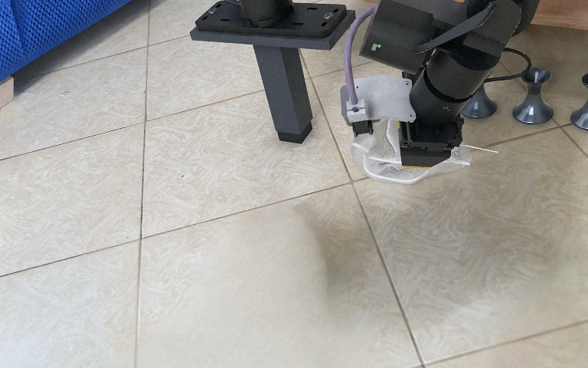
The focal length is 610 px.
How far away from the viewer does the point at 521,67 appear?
93.8cm

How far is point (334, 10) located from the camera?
0.767 metres

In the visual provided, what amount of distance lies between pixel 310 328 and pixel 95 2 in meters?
0.899

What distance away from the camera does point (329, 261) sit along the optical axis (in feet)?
2.350

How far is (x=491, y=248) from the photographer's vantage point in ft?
2.243

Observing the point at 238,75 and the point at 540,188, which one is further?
the point at 238,75

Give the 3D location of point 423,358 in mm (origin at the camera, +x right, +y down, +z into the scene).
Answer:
(126, 170, 598)

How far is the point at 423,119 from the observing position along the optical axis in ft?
2.163

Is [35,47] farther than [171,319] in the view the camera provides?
Yes

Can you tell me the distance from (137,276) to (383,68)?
52.4 centimetres

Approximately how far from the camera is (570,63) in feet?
3.024

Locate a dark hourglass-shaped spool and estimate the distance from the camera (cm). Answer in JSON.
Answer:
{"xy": [537, 77], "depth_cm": 82.0}

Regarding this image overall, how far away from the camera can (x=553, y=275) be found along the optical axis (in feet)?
2.103

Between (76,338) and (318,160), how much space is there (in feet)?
1.276

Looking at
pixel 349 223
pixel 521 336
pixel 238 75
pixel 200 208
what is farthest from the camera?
pixel 238 75

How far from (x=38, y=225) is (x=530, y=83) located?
27.75 inches

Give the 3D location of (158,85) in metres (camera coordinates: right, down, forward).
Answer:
(-0.249, -0.180, 1.122)

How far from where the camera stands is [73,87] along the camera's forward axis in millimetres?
1182
